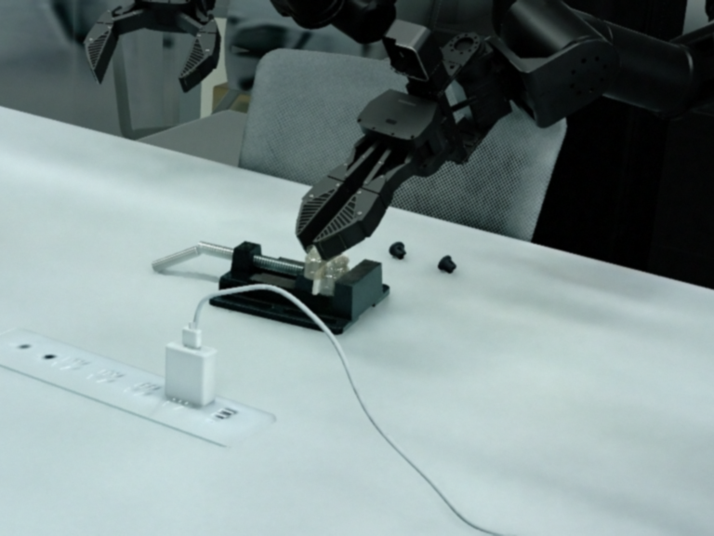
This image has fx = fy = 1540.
(1) Please estimate how far the spot at [528, 221] lies from the white power adapter @ [186, 379]. Give it in m. A rough figure will do.
Solution: 0.6 m
(2) Please estimate how far the glass vial @ [319, 271] lies from the white charger cable @ [188, 334]. Give it in m. A rough figure will do.
Solution: 0.2 m
(3) Please estimate how far the spot at [291, 208] lies from the spot at [606, 252]. Give it in m. A rough figure will do.
Solution: 0.6 m
(4) Please estimate how far the spot at [212, 400] lies from the spot at [481, 158]. Give it in m. A rough figure will do.
Solution: 0.6 m
(5) The glass vial @ [319, 271] is how far from the camera in m? A rough figure will do.
Solution: 1.5 m
(6) How far into the scene is the white charger cable @ [188, 334], counting from the camera in m? A rough figure will do.
Solution: 1.3 m
(7) How much farther from the viewer is the spot at [481, 158] than the spot at [416, 524] in m? A rough figure will do.
Solution: 0.7 m
